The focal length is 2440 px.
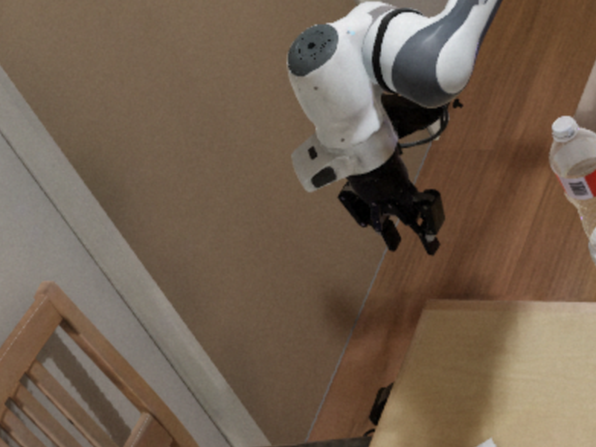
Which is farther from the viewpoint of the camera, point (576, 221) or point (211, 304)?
point (576, 221)

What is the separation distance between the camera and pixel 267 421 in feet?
14.844

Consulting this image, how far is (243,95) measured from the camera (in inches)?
175.25

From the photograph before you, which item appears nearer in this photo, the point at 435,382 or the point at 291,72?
the point at 291,72

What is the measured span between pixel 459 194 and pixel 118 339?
40.60 inches

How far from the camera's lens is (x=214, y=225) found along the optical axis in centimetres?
437.4

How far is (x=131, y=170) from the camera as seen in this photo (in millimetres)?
4164

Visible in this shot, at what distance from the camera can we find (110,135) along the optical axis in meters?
4.113

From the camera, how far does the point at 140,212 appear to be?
4.187 metres

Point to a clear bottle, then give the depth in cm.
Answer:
(593, 167), 275.4 cm

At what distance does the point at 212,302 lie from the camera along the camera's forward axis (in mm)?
4371

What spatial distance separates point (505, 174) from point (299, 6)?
0.592 metres

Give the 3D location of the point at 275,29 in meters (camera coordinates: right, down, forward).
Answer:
(-0.043, -0.360, 4.541)

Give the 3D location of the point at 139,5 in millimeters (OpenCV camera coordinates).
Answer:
(-271, -373, 4180)

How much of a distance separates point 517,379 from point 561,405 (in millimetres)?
93

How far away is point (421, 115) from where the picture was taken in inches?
117.06

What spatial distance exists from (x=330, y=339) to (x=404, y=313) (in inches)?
6.37
